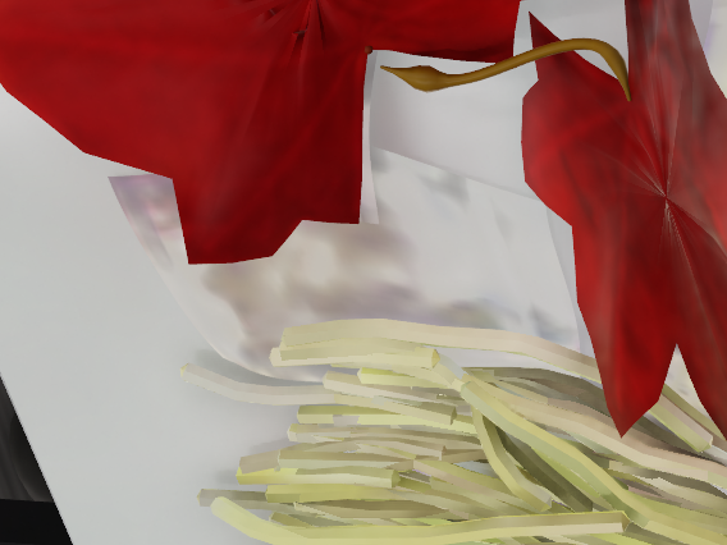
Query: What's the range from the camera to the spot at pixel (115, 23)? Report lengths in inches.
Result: That's 9.9 inches.
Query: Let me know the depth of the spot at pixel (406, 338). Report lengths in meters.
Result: I'd say 0.293 meters.
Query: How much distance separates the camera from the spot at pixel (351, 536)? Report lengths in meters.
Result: It's about 0.297 meters away.
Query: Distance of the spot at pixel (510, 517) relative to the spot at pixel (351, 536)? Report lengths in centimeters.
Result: My estimate is 4.2 centimeters.
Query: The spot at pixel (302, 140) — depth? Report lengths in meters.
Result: Roughly 0.259 meters.
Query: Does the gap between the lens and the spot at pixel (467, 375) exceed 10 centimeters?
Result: yes
